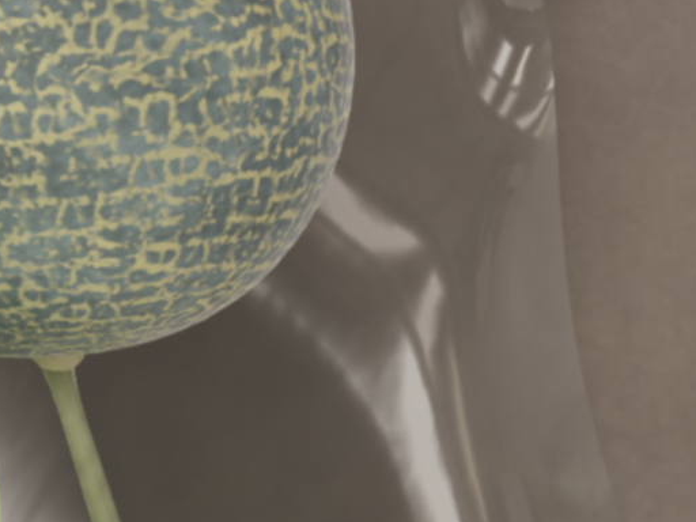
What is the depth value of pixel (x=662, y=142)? 436mm
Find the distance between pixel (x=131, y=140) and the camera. 306mm
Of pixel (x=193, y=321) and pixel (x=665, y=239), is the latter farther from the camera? Yep
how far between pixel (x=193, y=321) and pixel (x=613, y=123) 136mm
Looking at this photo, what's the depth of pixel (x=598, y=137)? 436mm
